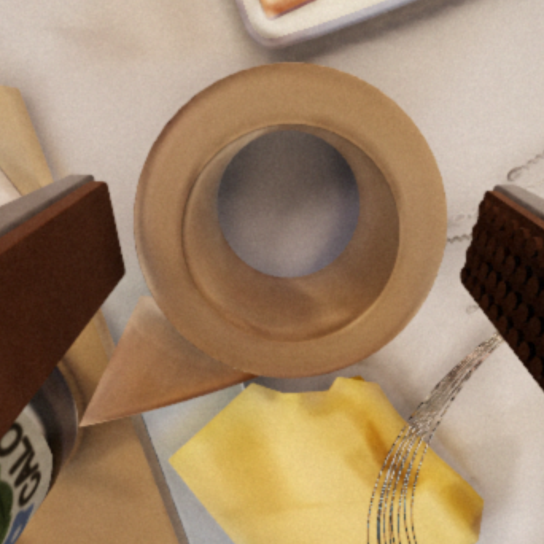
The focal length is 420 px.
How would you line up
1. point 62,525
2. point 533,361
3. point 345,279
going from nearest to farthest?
point 533,361 < point 345,279 < point 62,525

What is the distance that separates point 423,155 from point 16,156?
10.8cm

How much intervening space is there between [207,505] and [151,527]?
0.028 meters

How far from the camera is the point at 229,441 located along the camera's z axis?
0.476 ft

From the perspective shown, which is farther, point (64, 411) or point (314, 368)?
point (64, 411)

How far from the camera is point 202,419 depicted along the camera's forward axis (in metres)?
0.150

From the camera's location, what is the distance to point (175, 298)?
9.0 cm

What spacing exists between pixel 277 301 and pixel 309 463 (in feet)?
0.224

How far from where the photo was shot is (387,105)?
0.079 meters

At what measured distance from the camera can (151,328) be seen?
0.405ft

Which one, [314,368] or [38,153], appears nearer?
[314,368]

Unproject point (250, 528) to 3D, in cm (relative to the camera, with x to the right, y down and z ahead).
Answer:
(-0.9, 10.7, 15.8)

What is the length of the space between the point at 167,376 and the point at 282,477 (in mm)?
72

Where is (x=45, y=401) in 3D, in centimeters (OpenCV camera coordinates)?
(-7.0, 4.2, 12.7)

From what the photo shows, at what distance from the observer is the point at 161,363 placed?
4.41 inches

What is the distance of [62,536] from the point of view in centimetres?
16.4

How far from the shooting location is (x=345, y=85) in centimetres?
7.8
